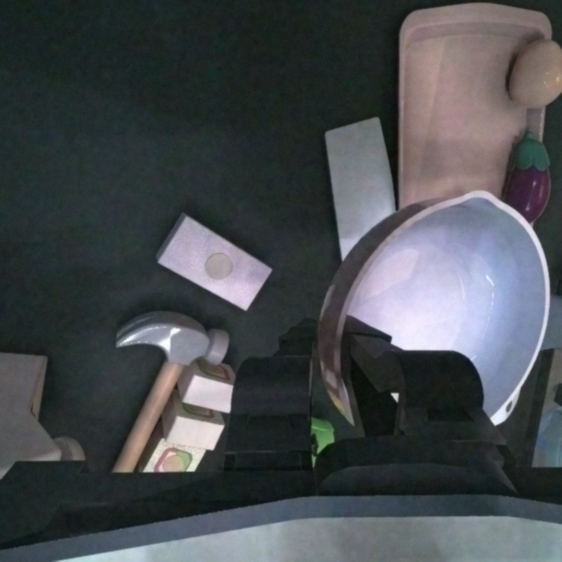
The camera is separated from the spot at x=440, y=385 by 96 mm.
Measured in 3D, the distance from the egg seen at x=533, y=66 to the purple eggplant seen at x=529, y=202 is 106 mm.
Between the spot at x=349, y=203 and the hammer seen at x=179, y=339, the one that lies farther from the camera is the spot at x=349, y=203.
Between the white block seen at x=187, y=247 and the purple eggplant seen at x=529, y=202, the one that lies farther from the camera is the purple eggplant.
Looking through the camera, the spot at x=174, y=155 is about 262 mm away.
The distance from the camera to the egg seen at x=533, y=66 is 306 mm.
Of the spot at x=356, y=160 and the spot at x=307, y=507, the one with the larger depth is the spot at x=356, y=160.
